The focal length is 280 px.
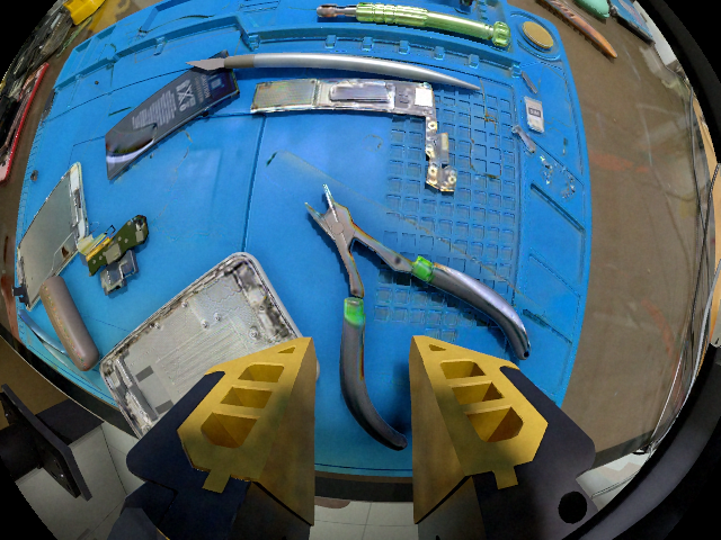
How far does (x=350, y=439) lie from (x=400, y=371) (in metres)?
0.044

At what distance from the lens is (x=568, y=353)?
11.8cm

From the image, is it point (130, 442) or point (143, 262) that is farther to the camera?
point (130, 442)

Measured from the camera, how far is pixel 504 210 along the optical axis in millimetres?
116

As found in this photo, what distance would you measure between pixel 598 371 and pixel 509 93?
0.172 meters

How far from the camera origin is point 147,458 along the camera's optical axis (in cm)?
3.0

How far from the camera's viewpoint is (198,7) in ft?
0.362

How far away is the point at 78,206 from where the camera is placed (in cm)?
11.3

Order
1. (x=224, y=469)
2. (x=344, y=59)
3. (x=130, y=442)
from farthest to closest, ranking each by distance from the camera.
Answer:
(x=130, y=442) → (x=344, y=59) → (x=224, y=469)

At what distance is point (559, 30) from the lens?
0.114 m

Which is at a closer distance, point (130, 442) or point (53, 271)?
point (53, 271)

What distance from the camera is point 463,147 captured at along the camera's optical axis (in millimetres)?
117

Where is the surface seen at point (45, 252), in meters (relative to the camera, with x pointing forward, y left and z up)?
(0.112, 0.236, 0.013)

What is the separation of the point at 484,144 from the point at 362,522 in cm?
143.6

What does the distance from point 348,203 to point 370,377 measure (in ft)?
0.253

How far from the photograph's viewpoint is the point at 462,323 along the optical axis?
0.119 metres

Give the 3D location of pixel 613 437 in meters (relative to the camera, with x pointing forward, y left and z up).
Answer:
(0.123, -0.194, -0.128)
